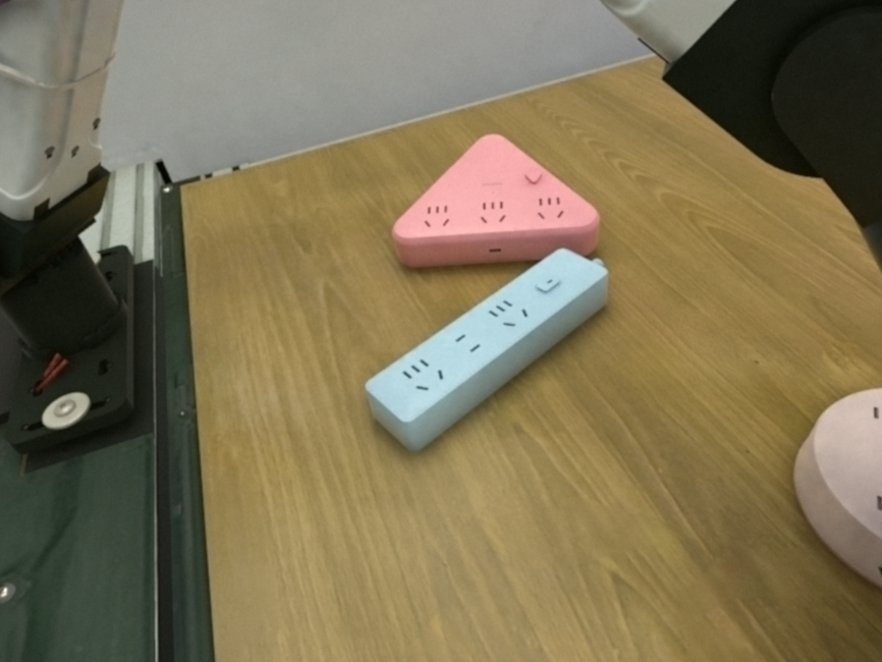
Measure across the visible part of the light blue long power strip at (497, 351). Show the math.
True size ≈ 4.9 cm
Endpoints: (467, 312), (515, 374)
Apparent size = √((515 − 467)² + (374 − 312)²) = 78 px
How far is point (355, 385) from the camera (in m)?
0.407
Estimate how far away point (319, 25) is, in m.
0.663
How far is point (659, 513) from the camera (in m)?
0.316
